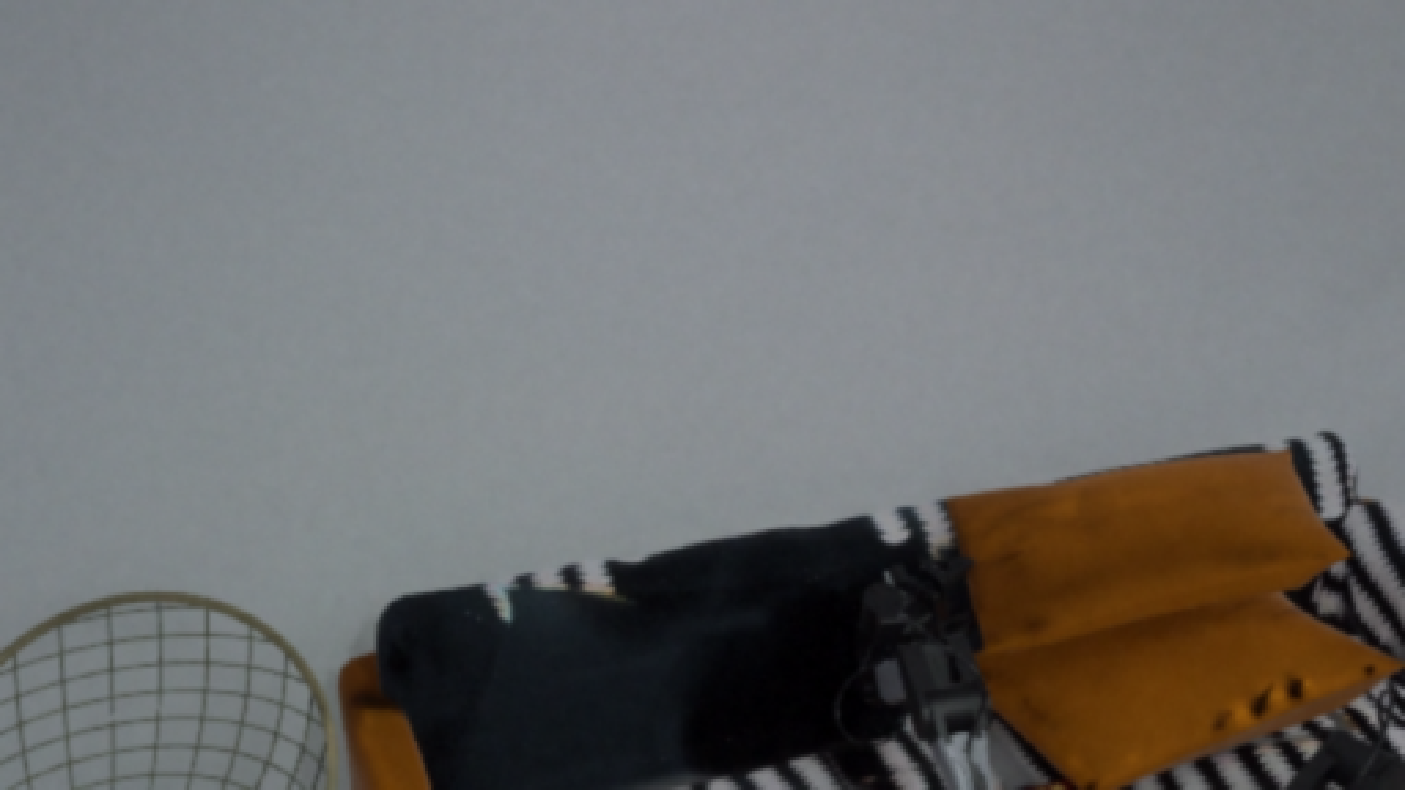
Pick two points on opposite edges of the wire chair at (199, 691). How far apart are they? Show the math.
Actual size: about 44.4 cm
Edges: (16, 691), (323, 691)
Apparent size = 323 - 16 = 307 px
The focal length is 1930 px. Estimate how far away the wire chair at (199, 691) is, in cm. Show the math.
Depth = focal length * actual size / apparent size = 1930 * 44.4 / 307 = 279.1 cm
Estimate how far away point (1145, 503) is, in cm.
277.0
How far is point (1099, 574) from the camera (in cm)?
267.4
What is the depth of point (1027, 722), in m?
2.775
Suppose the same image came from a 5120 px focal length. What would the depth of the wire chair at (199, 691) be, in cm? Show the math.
Depth = focal length * actual size / apparent size = 5120 * 44.4 / 307 = 740.5 cm
